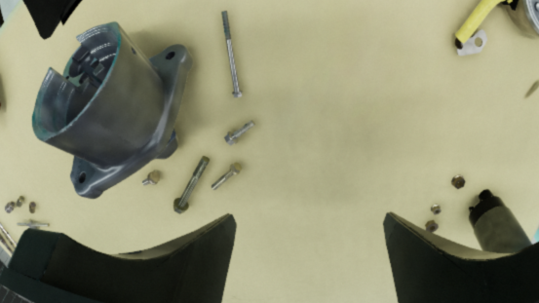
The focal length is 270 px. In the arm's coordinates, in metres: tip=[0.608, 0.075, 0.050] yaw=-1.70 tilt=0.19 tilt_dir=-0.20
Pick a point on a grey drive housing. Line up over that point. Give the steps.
Grey drive housing: pixel (106, 112)
Where the gripper would land: (308, 134)
Gap right in the image ≈ -0.096 m
Gap up in the image ≈ 0.068 m
Image right, in the arm's axes = (cos(yaw), sin(yaw)) = (cos(-1.70), sin(-1.70)) = (-0.129, -0.992)
Image up, in the arm's axes = (-sin(yaw), cos(yaw)) = (0.992, -0.129)
Move = gap right × image right + gap up × image up = -0.096 × (-0.129, -0.992) + 0.068 × (0.992, -0.129) = (0.080, 0.086) m
Target = tip + move = (0.608, 0.075) + (0.080, 0.086) = (0.688, 0.161) m
Length of the move = √(0.080² + 0.086²) = 0.117 m
Lined up before moving (within 0.02 m)? 0.117 ≥ 0.02, so no
